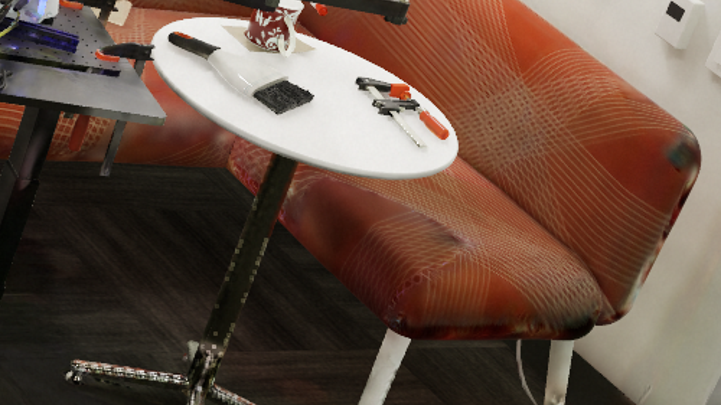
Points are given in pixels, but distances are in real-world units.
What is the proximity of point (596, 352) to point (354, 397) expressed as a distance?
0.639m

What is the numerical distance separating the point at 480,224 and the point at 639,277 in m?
0.349

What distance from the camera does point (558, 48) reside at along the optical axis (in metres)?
5.121

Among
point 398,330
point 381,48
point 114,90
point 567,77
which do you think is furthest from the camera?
point 381,48

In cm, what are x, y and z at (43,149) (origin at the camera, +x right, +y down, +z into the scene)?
(-56.6, -9.5, 429.9)

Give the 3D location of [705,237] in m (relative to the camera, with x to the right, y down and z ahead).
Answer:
(0.747, 0.075, 5.209)

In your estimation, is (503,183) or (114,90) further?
(503,183)

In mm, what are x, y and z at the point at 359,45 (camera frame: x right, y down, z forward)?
(-2, -363, 5555)

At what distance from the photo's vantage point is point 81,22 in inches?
168.37

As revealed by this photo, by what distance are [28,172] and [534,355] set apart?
5.485ft

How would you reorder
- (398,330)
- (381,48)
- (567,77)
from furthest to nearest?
(381,48)
(567,77)
(398,330)

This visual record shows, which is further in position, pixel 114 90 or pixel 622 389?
pixel 622 389

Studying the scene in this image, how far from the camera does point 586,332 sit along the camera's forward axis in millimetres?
4984

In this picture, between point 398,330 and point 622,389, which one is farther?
point 622,389

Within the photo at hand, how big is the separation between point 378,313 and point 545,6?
116.6 centimetres

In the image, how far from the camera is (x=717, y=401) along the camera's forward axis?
5.222 meters

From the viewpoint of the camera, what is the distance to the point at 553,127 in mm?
5071

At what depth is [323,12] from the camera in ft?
14.813

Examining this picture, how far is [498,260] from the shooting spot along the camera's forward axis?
4833mm

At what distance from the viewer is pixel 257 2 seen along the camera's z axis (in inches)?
144.80

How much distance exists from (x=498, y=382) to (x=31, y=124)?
5.151 feet

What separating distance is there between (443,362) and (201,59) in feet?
4.114

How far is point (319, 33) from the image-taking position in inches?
223.00
